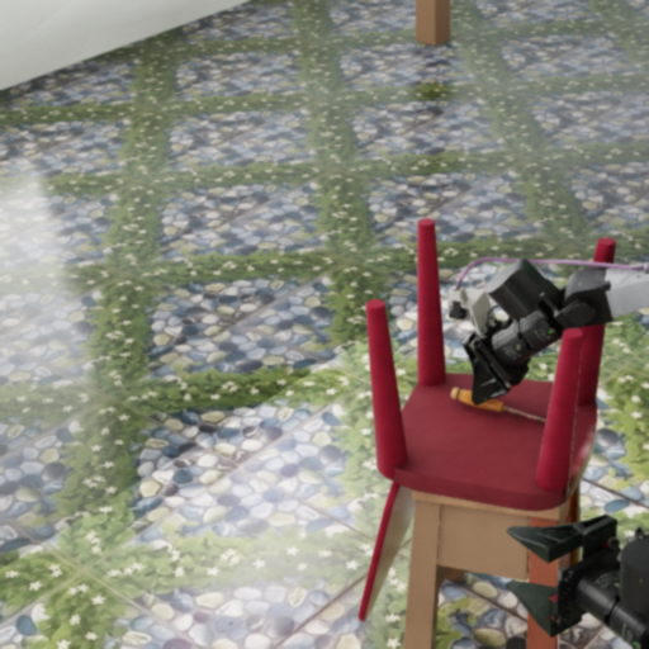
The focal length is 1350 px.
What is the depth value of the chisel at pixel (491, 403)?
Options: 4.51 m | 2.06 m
2.06 m
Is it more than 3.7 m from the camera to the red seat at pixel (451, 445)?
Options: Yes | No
No
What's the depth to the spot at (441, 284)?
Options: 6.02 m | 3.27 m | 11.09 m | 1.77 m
3.27 m
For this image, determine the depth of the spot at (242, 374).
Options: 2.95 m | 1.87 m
2.95 m
